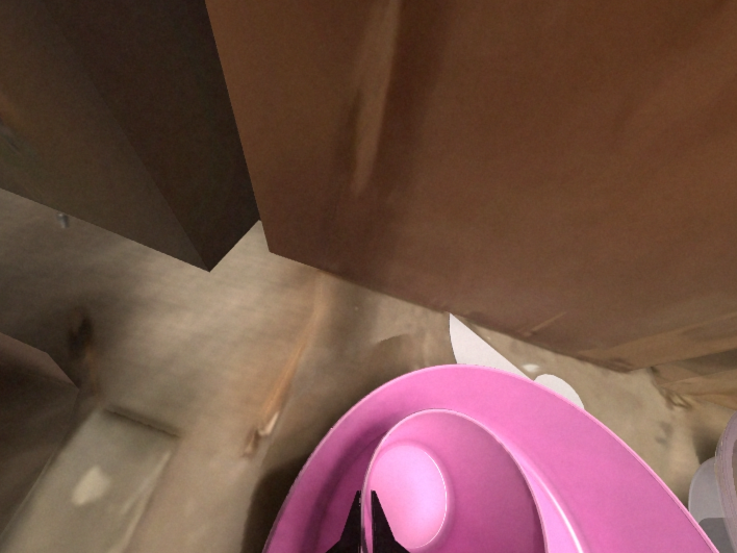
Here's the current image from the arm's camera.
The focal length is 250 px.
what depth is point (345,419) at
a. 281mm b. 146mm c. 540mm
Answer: b
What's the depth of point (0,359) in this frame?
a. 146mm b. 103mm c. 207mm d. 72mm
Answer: a
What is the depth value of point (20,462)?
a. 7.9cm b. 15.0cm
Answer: b
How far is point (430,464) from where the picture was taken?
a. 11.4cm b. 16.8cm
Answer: b
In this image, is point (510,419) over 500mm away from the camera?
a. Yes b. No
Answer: b
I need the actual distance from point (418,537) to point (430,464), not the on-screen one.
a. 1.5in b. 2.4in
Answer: a
